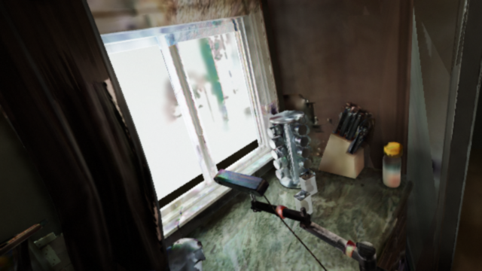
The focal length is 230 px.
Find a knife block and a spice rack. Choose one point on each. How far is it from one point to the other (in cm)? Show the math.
Knife block: pixel (338, 163), depth ≈ 106.7 cm
Spice rack: pixel (285, 154), depth ≈ 105.5 cm
Offset in the image plane ≈ 25.9 cm
Depth offset = 106.7 - 105.5 = 1.2 cm
Straight-line distance = √(offset in the image plane² + depth offset²) = √(25.9² + 1.2²) = 25.9 cm
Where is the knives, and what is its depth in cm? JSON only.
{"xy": [352, 123], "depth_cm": 95.8}
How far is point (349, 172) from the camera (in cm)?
104.6
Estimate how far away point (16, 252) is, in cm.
52.2
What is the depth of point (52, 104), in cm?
57.3
